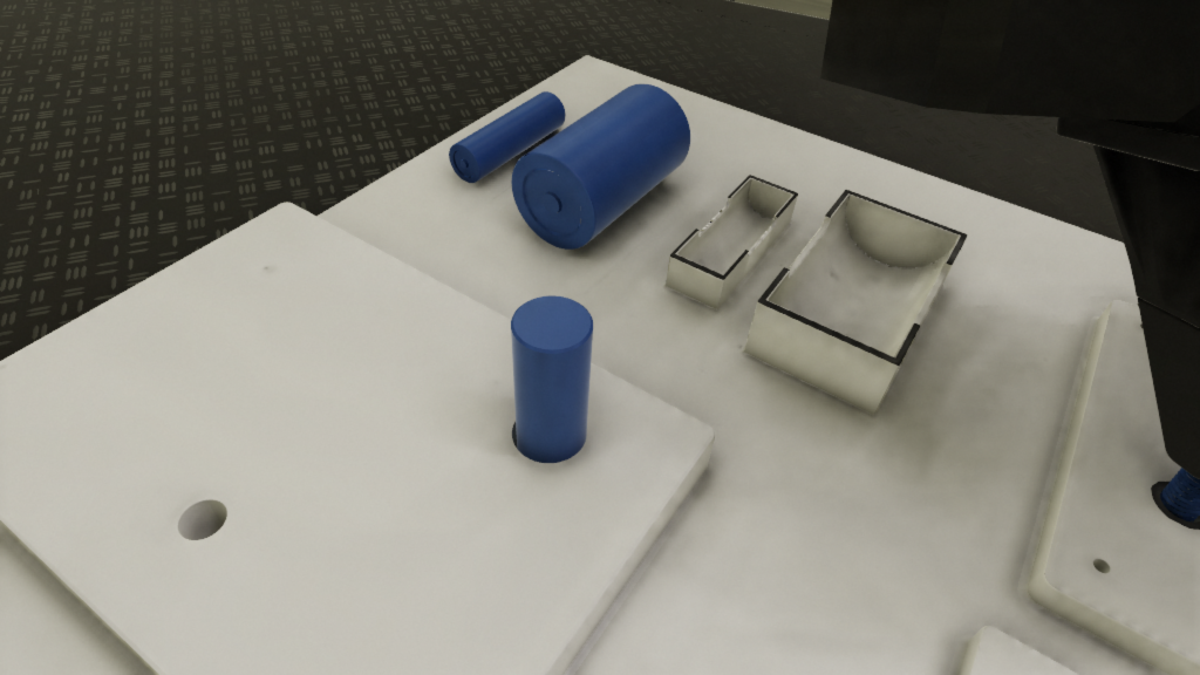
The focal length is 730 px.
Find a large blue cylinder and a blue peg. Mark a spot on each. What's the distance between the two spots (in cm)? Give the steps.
Large blue cylinder: pixel (566, 197), depth ≈ 22.0 cm
Blue peg: pixel (565, 363), depth ≈ 13.9 cm
Offset in the image plane ≈ 4.7 cm
Depth offset = 22.0 - 13.9 = 8.1 cm
Distance = √(offset in the image plane² + depth offset²) = √(4.7² + 8.1²) = 9.4 cm
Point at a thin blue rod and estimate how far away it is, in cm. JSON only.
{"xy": [543, 118], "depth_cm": 27.0}
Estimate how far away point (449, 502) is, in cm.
15.3
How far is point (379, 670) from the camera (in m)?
0.129
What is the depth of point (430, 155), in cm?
27.0
